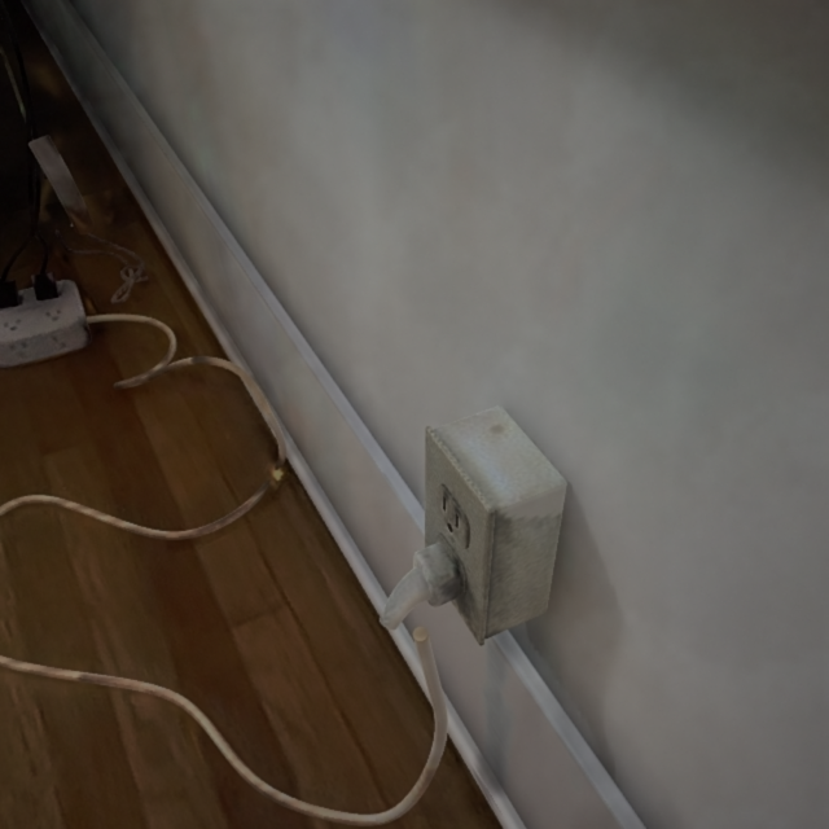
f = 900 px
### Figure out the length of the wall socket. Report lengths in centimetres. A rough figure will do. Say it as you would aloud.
Twelve centimetres

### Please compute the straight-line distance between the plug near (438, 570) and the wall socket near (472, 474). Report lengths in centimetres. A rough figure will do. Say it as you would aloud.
Six centimetres

